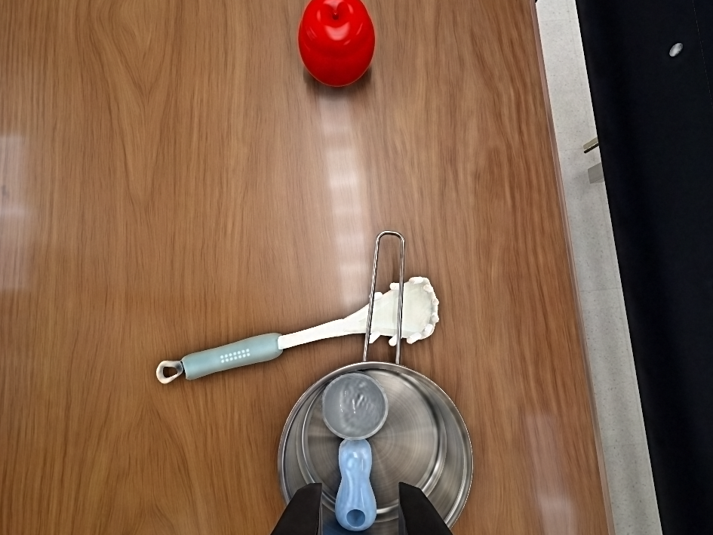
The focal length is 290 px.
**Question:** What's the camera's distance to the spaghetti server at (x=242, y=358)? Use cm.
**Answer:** 16.3

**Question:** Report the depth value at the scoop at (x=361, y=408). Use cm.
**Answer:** 16.7

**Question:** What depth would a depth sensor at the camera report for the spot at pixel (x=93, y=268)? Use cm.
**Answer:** 17.5

